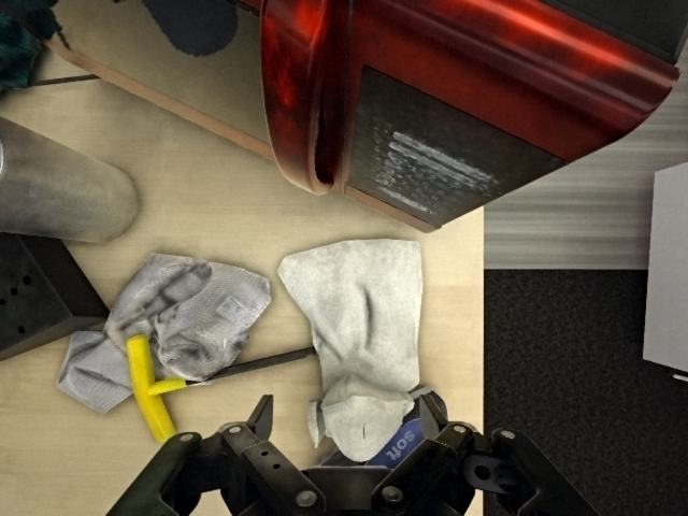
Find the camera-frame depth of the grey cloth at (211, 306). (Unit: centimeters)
33.6 cm.
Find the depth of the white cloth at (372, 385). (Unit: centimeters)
34.2 cm.
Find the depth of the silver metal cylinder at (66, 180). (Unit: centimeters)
28.2 cm.
